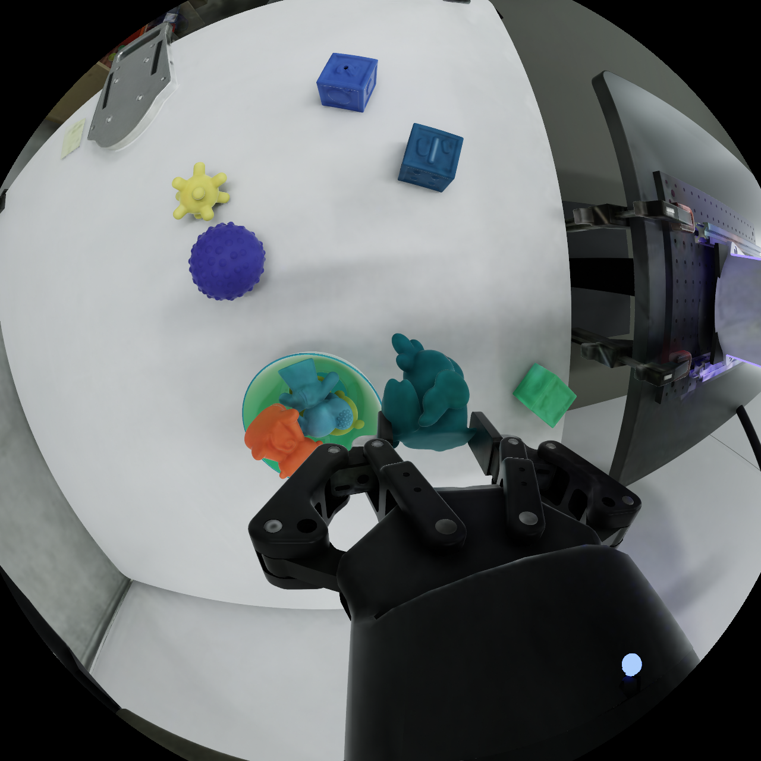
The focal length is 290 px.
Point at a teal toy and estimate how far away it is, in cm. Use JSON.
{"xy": [435, 417], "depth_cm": 13.8}
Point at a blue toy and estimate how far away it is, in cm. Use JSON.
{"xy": [326, 415], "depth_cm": 30.3}
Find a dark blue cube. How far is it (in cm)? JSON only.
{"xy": [420, 158], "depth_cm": 23.1}
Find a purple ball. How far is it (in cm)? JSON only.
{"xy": [221, 250], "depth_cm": 22.6}
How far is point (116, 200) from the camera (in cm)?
24.9
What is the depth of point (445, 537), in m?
0.067
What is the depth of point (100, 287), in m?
0.291
